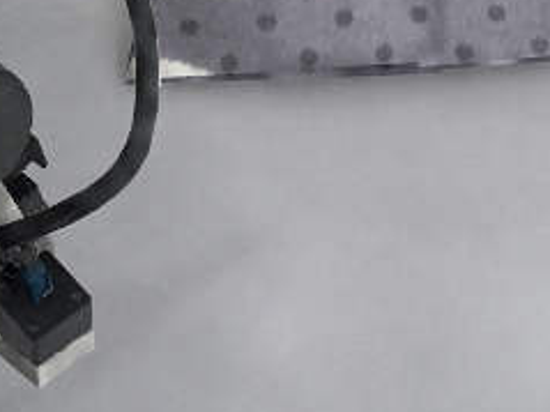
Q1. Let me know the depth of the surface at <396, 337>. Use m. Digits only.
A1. 2.29

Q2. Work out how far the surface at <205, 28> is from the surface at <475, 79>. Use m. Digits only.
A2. 0.13

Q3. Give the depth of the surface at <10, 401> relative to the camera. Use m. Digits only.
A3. 2.27

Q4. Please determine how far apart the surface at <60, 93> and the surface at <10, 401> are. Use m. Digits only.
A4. 0.16

